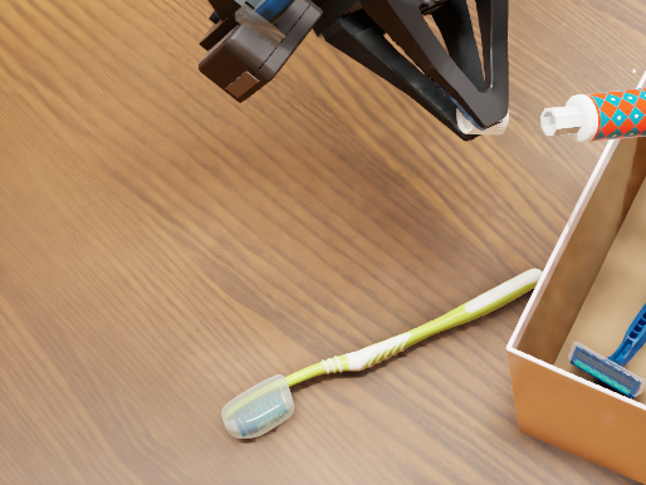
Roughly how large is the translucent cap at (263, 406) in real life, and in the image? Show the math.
Physical size ≈ 3.8 cm
Endpoints: (226, 428), (290, 392)
Apparent size = √((290 - 226)² + (428 - 392)²) = 73 px
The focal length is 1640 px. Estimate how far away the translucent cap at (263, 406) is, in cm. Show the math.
Distance = focal length · physical size / apparent size = 1640 · 3.8 / 73 = 85.4 cm
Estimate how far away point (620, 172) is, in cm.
87.1
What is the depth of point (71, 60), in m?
1.011
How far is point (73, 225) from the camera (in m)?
0.949
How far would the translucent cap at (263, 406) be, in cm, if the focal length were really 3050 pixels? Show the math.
Distance = focal length · physical size / apparent size = 3050 · 3.8 / 73 = 158.8 cm
